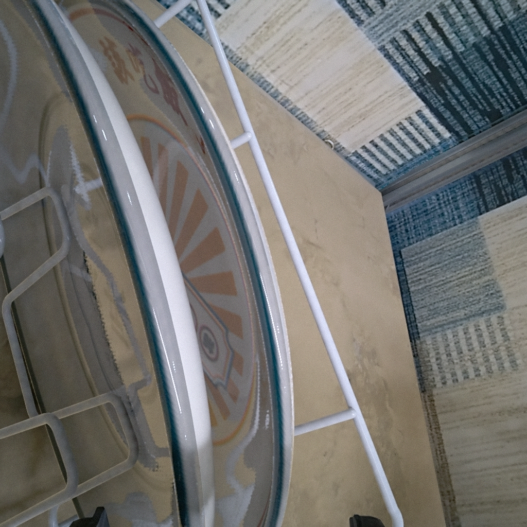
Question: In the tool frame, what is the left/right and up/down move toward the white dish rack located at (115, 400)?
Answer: Left by 44 millimetres, then down by 34 millimetres.

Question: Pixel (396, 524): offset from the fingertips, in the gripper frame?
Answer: Right by 66 millimetres, then down by 115 millimetres, then forward by 93 millimetres.

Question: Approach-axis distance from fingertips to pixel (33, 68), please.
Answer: 112 millimetres.

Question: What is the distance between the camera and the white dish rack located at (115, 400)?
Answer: 182 millimetres.

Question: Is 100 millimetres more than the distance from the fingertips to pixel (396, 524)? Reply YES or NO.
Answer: NO.

